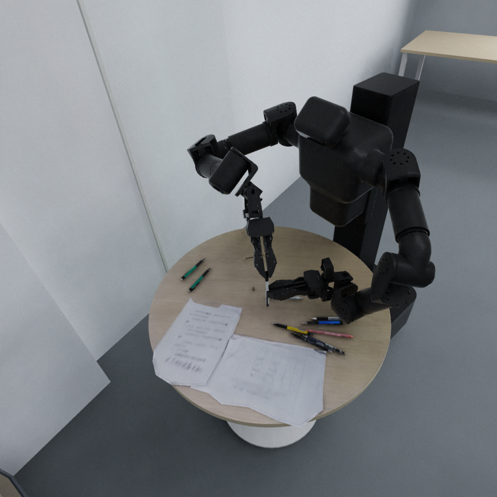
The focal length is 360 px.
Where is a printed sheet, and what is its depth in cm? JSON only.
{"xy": [198, 334], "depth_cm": 124.0}
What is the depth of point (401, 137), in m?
1.320
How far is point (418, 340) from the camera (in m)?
2.005
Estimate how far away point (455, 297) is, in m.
2.198
